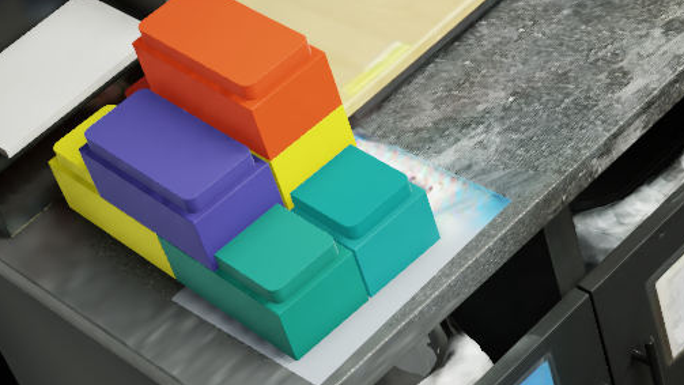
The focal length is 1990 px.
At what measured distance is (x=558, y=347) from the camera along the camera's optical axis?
80.85 inches

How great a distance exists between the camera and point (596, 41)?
6.777 ft

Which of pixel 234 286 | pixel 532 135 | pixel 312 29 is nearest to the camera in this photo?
pixel 234 286

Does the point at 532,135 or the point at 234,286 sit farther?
the point at 532,135

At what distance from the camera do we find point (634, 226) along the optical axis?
2136 millimetres

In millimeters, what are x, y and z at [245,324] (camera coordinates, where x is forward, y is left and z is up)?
(1888, 92, -125)

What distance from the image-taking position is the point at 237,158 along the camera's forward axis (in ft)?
6.039

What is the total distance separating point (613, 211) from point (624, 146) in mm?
178

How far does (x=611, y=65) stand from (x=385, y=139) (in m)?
0.243

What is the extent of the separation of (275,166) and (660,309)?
1.741 ft

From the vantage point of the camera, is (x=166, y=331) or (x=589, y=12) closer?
(x=166, y=331)

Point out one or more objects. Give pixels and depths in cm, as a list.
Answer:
- teal toy brick (396, 234): 186.5 cm
- purple toy brick (189, 174): 184.1 cm
- yellow toy brick (78, 188): 202.5 cm

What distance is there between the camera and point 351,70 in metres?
2.052

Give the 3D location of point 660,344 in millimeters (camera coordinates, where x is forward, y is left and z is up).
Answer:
(2190, -351, -168)

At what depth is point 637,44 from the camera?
2046 mm

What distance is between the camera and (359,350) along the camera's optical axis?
183.2 cm

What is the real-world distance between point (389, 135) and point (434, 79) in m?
0.090

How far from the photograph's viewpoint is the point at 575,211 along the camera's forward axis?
2168mm
